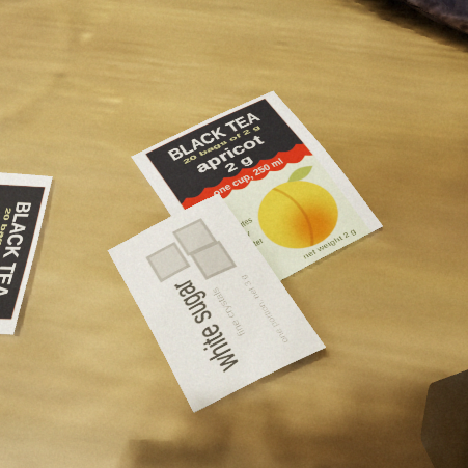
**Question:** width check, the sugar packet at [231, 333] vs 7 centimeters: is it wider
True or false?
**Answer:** False

